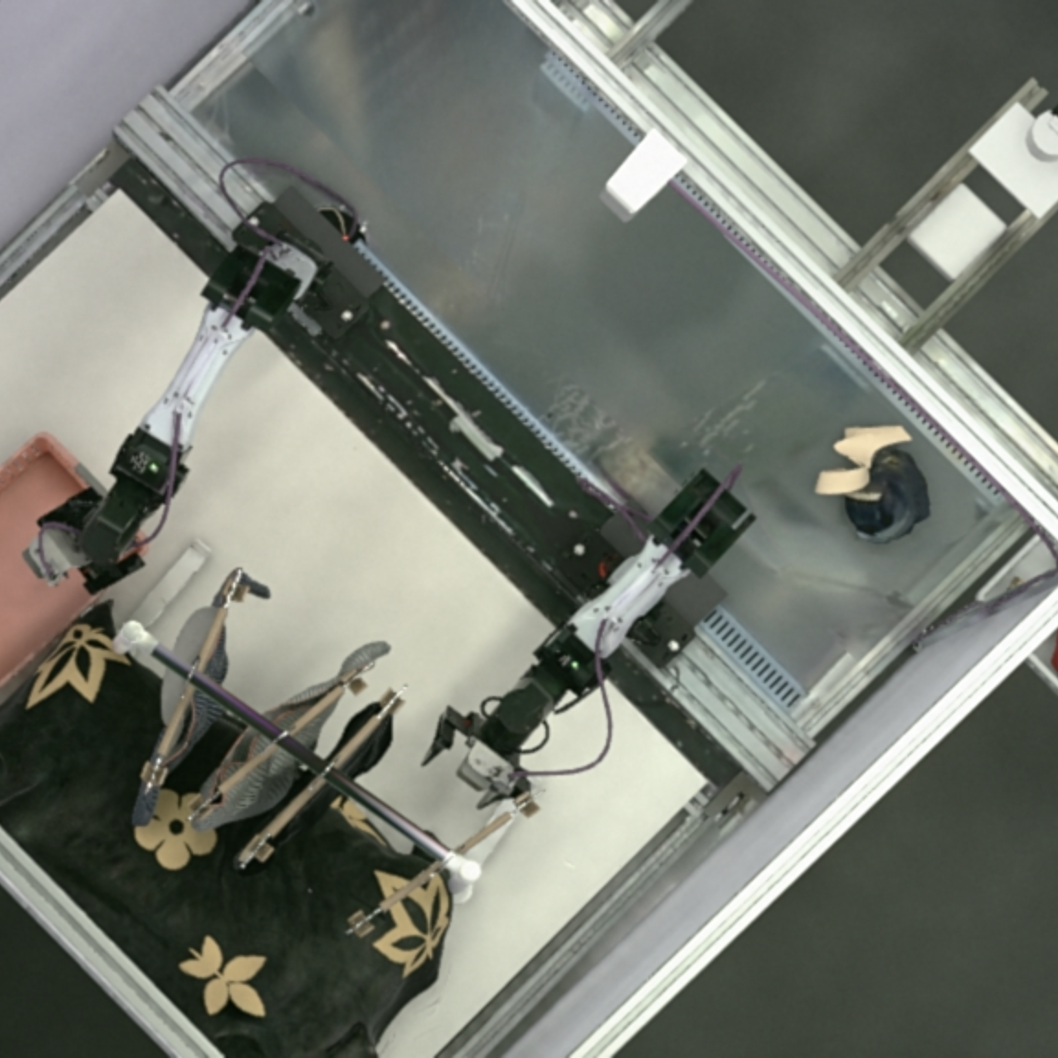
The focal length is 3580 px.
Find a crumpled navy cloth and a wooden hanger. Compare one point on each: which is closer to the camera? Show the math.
Crumpled navy cloth: at (878, 517), depth ≈ 467.7 cm
Wooden hanger: at (276, 827), depth ≈ 419.1 cm
Comparison: 419.1 < 467.7
Answer: wooden hanger
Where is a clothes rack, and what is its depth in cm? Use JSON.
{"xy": [151, 605], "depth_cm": 467.8}
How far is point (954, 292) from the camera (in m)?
4.735
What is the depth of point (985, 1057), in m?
5.402
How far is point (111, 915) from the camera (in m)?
4.497
